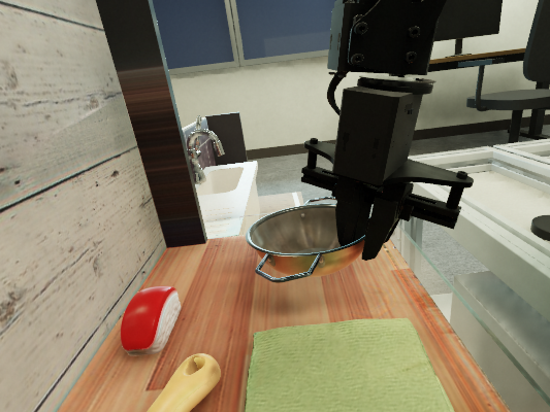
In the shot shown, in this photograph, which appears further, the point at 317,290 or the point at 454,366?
the point at 317,290

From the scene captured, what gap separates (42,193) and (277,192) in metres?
2.01

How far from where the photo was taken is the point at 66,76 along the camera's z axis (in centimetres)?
23.8

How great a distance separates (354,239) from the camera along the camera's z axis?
210 mm

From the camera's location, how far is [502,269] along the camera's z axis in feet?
1.03

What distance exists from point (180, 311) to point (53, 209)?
0.387 feet

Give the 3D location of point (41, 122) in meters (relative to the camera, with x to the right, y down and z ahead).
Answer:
(-0.146, -0.053, 0.209)

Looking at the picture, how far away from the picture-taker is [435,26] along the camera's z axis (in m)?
0.15

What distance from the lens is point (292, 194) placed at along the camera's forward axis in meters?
0.84

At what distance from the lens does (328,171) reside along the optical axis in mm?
218

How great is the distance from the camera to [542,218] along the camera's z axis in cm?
39.7

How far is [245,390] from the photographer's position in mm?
188

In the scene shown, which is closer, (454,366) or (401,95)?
(401,95)

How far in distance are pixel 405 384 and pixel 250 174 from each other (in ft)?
1.63

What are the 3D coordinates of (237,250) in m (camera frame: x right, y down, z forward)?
(-0.039, 0.048, 0.347)

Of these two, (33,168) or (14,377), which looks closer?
(14,377)

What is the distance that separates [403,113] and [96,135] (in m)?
0.23
